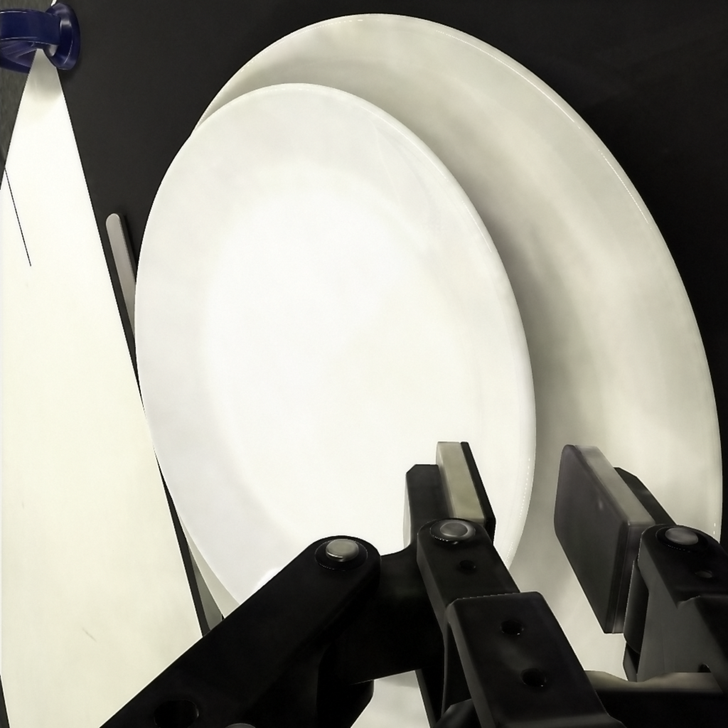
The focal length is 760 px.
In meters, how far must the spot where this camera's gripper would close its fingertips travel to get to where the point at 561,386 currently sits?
0.04

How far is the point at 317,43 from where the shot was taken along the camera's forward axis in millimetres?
223

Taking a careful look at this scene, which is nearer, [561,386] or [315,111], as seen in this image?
[561,386]

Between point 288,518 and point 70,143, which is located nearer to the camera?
point 288,518

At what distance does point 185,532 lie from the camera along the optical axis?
32.6 cm

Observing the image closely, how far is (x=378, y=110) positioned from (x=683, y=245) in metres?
0.09

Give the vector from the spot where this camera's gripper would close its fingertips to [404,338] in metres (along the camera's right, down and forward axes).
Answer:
(-0.020, -0.034, 0.061)

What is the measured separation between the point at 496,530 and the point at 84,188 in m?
0.30

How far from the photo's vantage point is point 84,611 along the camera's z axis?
50.9 centimetres

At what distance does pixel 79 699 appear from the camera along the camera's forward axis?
54.7 cm

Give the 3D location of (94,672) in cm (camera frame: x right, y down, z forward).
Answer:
(-18.3, 21.0, 51.6)

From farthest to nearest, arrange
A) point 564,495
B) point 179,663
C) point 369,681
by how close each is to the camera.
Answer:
point 564,495, point 369,681, point 179,663

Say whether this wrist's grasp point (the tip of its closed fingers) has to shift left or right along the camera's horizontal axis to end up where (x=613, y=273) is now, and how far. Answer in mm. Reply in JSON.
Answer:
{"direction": "right", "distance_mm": 24}

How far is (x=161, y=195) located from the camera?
11.12 inches

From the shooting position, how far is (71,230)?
42.2 cm

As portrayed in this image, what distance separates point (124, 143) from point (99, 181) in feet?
0.11

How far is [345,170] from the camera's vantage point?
23.0 centimetres

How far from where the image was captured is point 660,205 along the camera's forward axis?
7.24 inches

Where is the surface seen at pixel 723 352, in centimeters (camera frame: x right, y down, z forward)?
(8.5, -0.3, 17.9)

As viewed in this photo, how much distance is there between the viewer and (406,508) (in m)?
0.15

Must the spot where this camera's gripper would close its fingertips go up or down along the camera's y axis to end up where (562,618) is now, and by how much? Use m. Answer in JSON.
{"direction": "down", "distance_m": 0.043}

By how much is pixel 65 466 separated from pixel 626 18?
1.394 feet

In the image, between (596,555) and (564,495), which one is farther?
(564,495)

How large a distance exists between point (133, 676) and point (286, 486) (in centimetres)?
26.3

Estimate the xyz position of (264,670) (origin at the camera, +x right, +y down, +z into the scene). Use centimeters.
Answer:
(-1.2, 3.6, 9.0)

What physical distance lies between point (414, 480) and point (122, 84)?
0.28m

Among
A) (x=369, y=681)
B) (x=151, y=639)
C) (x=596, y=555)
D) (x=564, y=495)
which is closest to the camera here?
(x=369, y=681)
